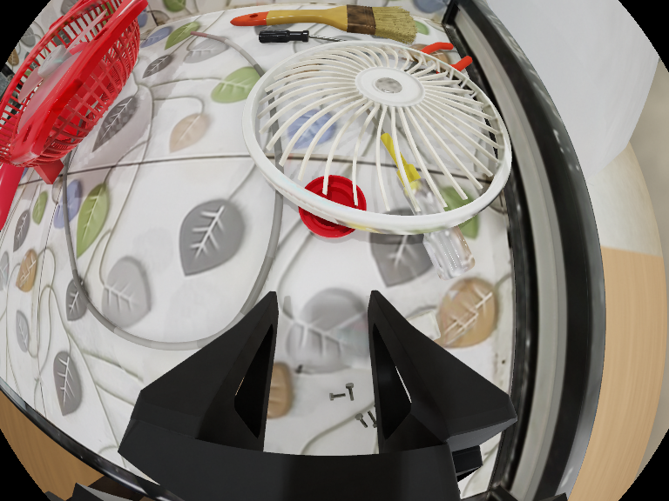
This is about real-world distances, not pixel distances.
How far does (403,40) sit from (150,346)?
348mm

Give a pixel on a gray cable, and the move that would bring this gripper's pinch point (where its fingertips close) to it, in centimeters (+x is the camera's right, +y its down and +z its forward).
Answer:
[199,344], offset (-7.2, 3.0, 1.3)

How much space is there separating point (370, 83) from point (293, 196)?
9.2cm

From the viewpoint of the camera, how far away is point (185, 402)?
43mm

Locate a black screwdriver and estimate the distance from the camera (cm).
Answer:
(297, 36), 18.8 cm

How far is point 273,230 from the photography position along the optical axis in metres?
0.15

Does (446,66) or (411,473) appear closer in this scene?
(411,473)

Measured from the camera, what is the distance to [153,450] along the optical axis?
3.3 centimetres

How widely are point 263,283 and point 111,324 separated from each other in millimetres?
118

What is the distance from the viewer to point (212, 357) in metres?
0.06

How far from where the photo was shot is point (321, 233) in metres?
0.15

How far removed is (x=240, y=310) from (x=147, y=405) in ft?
0.32

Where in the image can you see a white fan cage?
(413,95)

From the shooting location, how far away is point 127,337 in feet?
0.41

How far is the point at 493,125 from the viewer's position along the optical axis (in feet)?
0.53

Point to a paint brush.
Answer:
[402,27]

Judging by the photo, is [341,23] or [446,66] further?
[341,23]

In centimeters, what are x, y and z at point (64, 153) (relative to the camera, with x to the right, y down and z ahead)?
(-25.2, -9.1, 13.7)

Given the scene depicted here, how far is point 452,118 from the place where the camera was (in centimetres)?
14.0

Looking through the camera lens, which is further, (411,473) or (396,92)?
(396,92)

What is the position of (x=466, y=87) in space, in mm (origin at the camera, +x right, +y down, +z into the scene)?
(113, -140, 174)
